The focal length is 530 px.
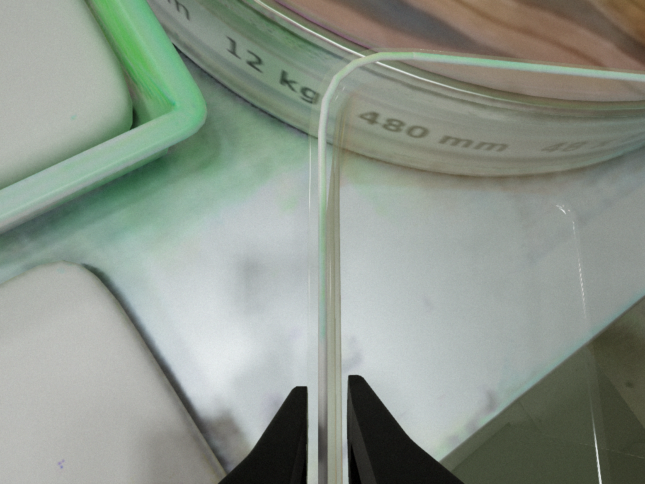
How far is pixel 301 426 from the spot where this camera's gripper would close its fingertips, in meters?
0.026

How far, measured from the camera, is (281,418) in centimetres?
9.9

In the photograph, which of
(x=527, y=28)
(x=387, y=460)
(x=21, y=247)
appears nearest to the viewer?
(x=387, y=460)

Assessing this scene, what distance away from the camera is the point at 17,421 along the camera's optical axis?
197 millimetres

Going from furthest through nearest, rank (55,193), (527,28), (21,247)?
(21,247), (527,28), (55,193)

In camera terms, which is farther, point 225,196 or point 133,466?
point 225,196

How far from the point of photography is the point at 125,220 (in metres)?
0.251

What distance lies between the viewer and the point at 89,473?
0.198m

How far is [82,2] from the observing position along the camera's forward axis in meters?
0.237

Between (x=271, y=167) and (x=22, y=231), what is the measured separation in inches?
4.66

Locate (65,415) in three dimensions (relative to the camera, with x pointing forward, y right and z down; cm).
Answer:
(20.0, -9.7, 6.5)

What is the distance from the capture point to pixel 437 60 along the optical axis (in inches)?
5.07

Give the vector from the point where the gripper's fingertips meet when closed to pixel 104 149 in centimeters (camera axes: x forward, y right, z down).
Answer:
(7.6, -8.2, -7.1)

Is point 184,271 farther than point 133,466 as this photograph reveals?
Yes

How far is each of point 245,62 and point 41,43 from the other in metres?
0.084

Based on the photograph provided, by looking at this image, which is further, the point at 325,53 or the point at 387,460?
the point at 325,53

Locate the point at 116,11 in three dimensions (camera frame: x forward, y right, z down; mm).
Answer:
(213, -82, -92)

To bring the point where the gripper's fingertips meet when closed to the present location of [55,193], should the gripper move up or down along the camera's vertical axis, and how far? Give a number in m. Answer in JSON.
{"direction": "up", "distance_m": 0.054}

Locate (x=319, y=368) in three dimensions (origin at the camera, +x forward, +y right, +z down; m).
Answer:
(0.106, -0.001, 0.025)

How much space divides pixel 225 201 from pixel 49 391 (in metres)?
0.111

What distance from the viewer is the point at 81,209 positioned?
24.8cm

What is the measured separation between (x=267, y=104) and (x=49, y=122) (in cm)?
9.9

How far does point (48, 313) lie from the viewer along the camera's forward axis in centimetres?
20.8

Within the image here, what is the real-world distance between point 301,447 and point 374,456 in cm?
2.1

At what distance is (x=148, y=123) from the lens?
202mm

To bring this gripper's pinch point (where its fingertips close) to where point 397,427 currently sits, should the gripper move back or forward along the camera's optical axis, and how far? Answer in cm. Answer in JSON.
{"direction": "back", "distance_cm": 3.3}

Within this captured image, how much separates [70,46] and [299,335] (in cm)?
16.2
